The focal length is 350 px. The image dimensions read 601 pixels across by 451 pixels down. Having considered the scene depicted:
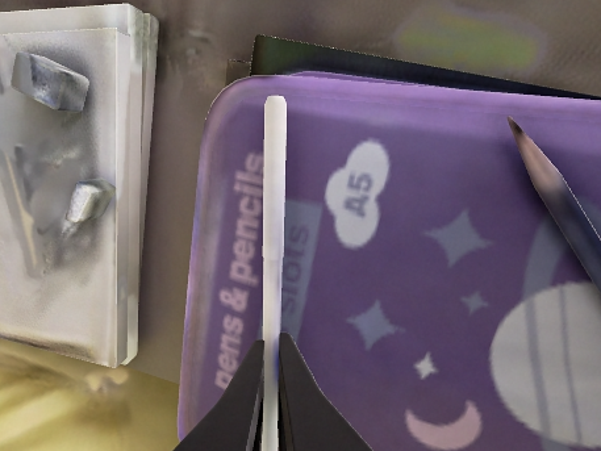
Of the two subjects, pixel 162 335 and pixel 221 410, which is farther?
pixel 162 335

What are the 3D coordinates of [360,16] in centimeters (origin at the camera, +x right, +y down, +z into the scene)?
(3.0, -11.0, 18.0)

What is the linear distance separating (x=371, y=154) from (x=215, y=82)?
0.418ft

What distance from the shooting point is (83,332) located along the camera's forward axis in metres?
0.219

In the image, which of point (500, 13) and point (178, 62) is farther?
point (178, 62)

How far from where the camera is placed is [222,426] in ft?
0.214

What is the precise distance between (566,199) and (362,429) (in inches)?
4.07

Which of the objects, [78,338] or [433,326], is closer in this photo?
[433,326]

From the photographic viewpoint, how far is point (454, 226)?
0.117 meters

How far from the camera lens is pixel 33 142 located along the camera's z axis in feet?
0.631

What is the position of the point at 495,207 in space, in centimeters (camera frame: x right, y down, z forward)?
(6.1, -0.6, 11.4)

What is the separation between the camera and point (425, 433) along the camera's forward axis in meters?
0.131

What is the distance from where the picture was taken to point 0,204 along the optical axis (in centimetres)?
20.7

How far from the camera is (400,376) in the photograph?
0.416 feet

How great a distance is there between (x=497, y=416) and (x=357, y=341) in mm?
52

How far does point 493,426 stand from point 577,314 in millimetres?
47

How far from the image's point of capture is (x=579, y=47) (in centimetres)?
16.9
